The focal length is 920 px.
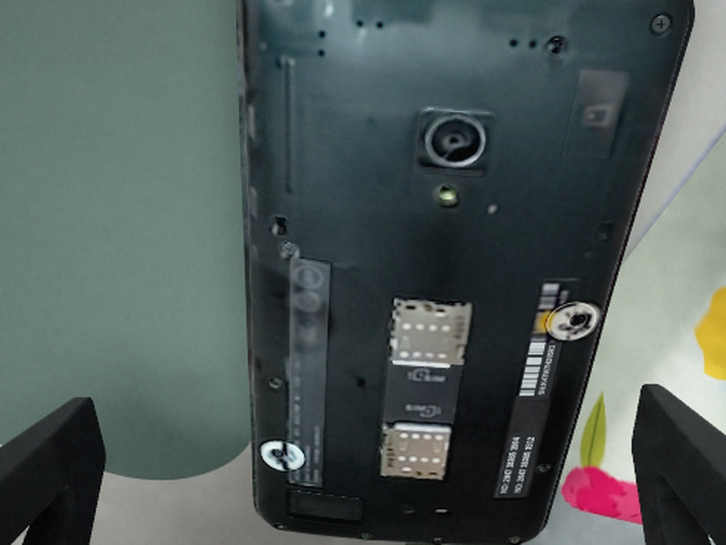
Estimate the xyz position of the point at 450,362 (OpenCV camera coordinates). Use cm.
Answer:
(1.8, 1.8, 18.4)

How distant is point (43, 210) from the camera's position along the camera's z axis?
0.176 meters

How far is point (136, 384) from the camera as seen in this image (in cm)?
20.5

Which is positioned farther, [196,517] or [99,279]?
[196,517]

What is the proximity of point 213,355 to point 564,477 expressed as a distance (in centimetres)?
33.9

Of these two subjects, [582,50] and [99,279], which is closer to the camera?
[582,50]

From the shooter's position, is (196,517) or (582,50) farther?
(196,517)

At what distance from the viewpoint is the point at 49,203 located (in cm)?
17.5

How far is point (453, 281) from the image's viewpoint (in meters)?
0.171

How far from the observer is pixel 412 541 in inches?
8.85

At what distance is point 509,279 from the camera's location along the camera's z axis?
0.560 feet

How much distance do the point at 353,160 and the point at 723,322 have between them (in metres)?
0.286

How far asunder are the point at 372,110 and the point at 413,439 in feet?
0.264

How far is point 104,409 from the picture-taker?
21.0 cm

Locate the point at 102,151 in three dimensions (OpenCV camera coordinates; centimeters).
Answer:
(-4.6, -2.2, 16.7)

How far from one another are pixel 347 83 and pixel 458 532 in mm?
121

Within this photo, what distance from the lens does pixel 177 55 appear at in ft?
0.506
